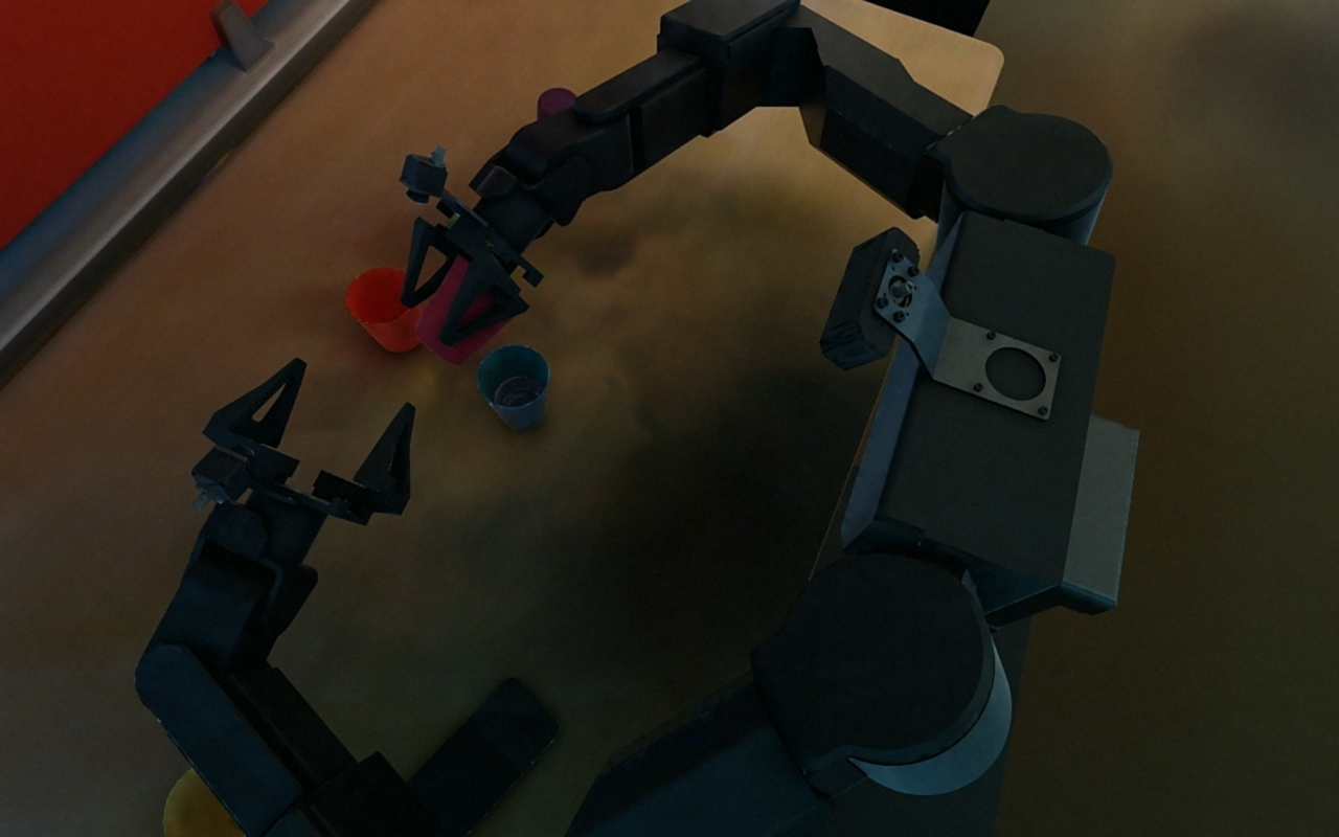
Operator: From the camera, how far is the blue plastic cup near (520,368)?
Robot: 0.827 metres
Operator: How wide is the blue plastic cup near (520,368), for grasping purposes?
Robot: 0.074 metres
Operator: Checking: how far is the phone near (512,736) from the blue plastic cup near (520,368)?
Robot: 0.381 metres
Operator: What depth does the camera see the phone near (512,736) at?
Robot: 0.700 metres
